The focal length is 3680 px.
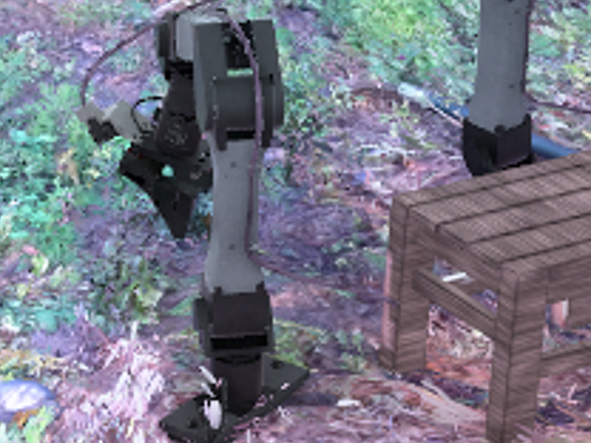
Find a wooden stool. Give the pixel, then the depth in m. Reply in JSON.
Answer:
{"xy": [492, 222], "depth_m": 4.262}

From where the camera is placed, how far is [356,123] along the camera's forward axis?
5.039 metres

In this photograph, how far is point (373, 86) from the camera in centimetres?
509.6

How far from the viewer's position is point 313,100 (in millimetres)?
4841

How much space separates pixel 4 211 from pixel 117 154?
13.95 inches

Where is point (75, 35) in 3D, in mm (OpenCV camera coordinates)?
(-314, -266, 5241)

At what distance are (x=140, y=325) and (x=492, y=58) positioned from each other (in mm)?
579

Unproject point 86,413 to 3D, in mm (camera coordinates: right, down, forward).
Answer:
(-240, 221, 4231)

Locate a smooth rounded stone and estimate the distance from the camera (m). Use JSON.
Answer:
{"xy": [7, 398], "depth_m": 4.285}

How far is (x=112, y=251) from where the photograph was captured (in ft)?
14.925

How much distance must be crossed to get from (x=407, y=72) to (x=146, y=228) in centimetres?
59.1

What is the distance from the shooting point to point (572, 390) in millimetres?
4287

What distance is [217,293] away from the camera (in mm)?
4214

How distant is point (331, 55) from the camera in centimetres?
509.5

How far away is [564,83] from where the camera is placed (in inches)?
200.10
